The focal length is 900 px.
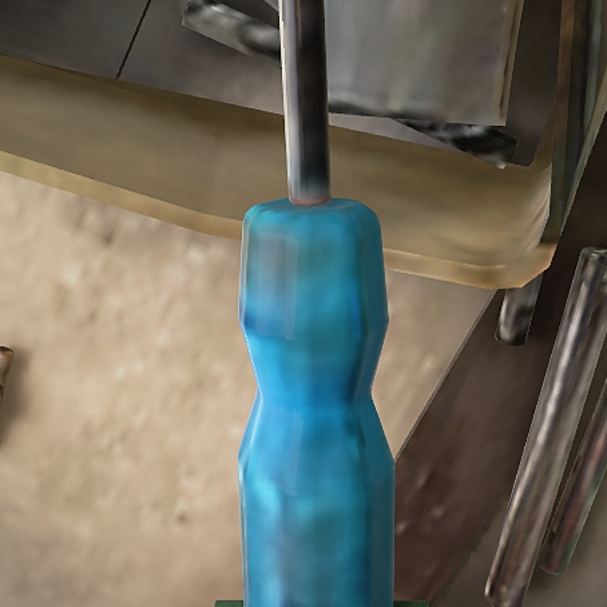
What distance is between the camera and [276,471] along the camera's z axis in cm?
12.6

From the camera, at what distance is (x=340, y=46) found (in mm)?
200

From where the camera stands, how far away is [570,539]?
0.302 meters

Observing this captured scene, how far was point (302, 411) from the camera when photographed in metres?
0.124

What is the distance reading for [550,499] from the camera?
291mm

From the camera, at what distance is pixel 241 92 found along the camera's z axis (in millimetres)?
255

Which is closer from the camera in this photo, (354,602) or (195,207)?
(354,602)

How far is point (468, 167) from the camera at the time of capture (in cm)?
26.7

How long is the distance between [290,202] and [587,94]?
0.096m

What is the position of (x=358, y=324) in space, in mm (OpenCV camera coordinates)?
(7, 3, 120)

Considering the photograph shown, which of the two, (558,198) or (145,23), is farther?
(145,23)

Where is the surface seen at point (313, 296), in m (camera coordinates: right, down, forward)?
(0.001, -0.001, 0.118)

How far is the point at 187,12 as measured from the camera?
240 millimetres

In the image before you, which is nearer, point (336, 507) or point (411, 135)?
point (336, 507)

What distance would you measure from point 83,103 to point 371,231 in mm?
159

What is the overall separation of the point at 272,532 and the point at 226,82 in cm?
15.8

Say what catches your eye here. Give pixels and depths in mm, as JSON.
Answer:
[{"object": "blue handled screwdriver", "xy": [317, 360], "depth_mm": 120}]
